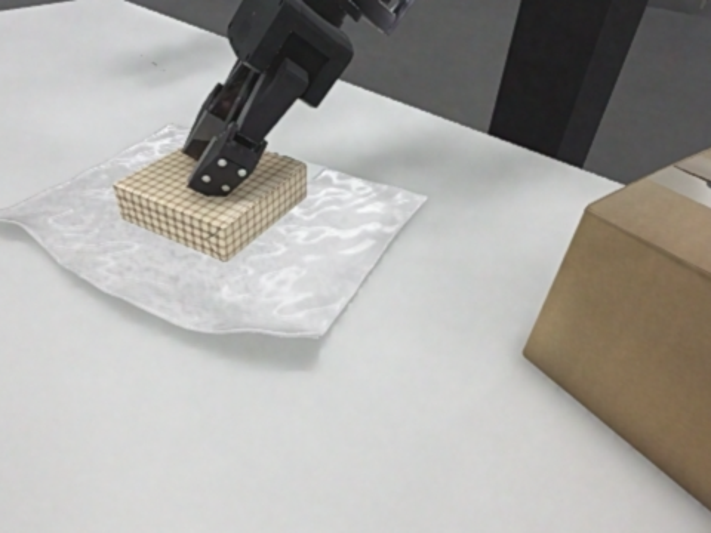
1. From the point at [108, 333], how far is the point at [202, 31]?
[A] 1.385 meters
[B] 0.632 meters
B
2. How far is the clear bubble wrap at [308, 249] to the point at [221, 96]?
[A] 0.220 meters
[B] 0.121 meters
[C] 0.734 meters
[D] 0.402 meters
B
3. How far is it from the point at [451, 520] over to the point at [390, 111]?
[A] 0.886 meters
[B] 1.258 meters
[C] 0.440 meters
[D] 0.624 meters
C
